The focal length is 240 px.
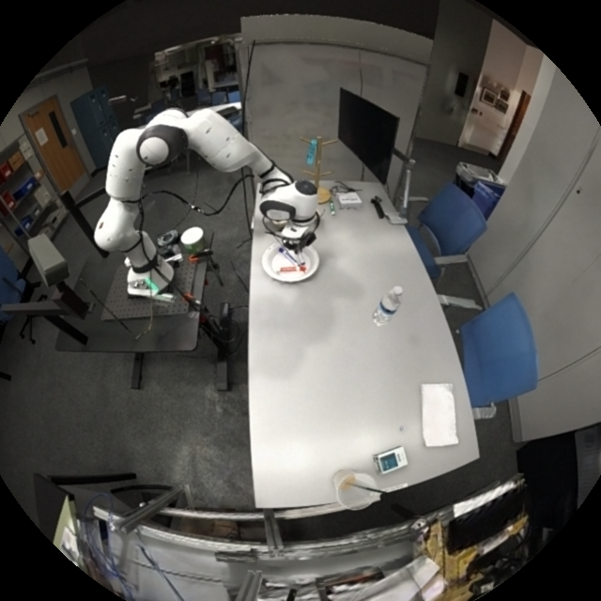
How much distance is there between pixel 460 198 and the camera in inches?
45.51

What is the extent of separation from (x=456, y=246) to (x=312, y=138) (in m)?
1.290

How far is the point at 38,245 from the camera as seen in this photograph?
0.215 meters

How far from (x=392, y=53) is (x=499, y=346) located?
187.0 cm

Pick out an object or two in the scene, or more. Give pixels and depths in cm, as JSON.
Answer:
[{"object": "white paper", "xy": [436, 416], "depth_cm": 63.8}, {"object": "white plate", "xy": [311, 255], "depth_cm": 96.8}, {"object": "clear water bottle", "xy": [383, 307], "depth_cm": 72.1}, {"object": "chair", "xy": [507, 348], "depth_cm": 73.0}, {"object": "plastic cup", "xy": [352, 482], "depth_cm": 42.2}]

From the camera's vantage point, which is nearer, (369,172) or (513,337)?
(513,337)

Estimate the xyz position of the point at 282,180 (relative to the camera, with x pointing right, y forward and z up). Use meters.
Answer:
(-0.057, 0.680, 0.372)

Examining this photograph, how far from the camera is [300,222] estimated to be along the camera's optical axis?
0.729 metres

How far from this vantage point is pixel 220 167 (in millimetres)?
515

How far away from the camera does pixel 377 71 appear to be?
105.3cm

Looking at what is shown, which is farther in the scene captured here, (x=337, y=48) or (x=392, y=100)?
(x=392, y=100)

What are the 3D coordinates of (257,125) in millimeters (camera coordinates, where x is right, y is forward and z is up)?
(-312, 1404, 1278)

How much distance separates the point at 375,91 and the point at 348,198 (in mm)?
998

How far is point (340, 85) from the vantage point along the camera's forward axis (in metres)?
1.168

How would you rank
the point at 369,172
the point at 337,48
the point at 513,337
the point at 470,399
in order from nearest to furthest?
the point at 513,337, the point at 470,399, the point at 337,48, the point at 369,172

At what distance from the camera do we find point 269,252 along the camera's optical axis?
96.5 cm

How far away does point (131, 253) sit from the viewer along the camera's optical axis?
65.4 centimetres

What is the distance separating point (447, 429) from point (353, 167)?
76.63 inches
